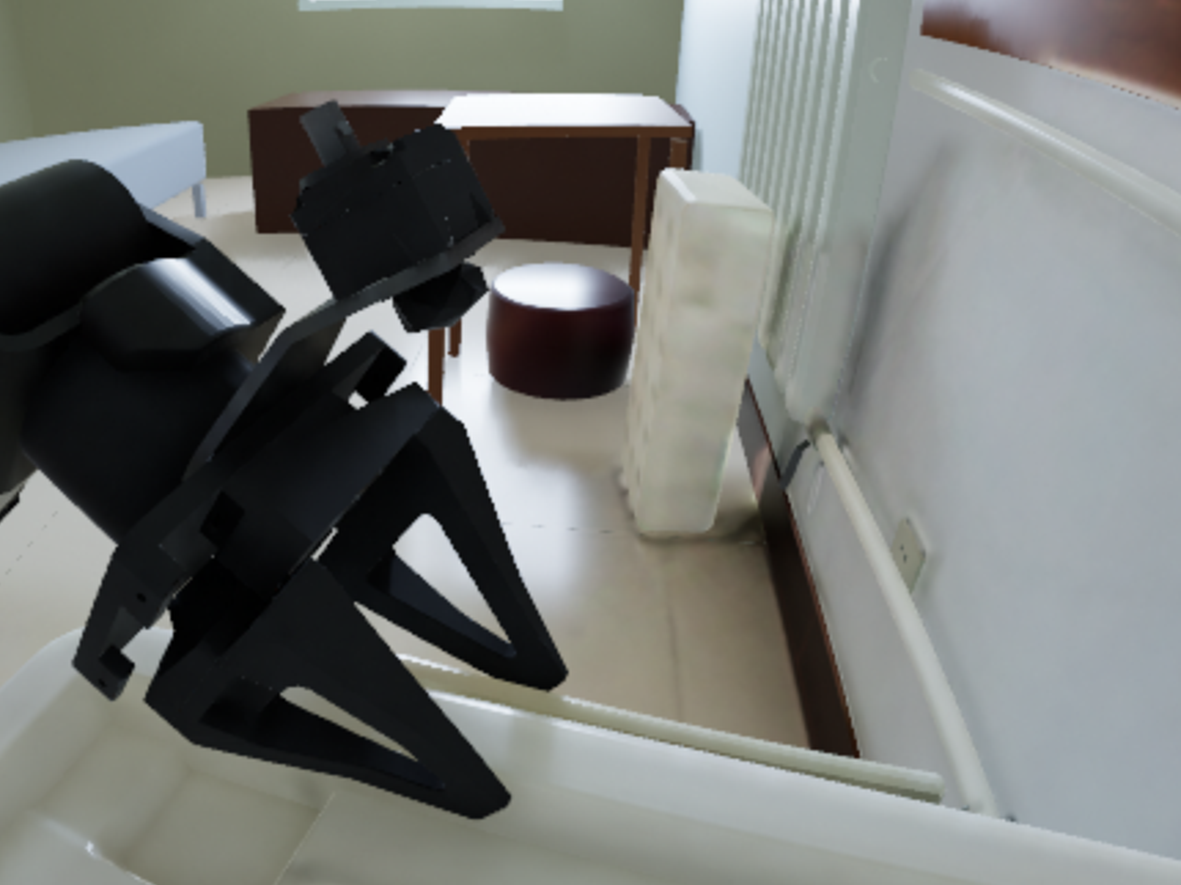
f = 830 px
[request] Please compare the white radiator at (803,127) and the dark red cylinder at (580,325) and say which is nearer to the camera.
[reply] The white radiator
[request] Estimate the dark red cylinder at (580,325)'s real width, not how big it looks in the image.
[reply] Roughly 1.1ft
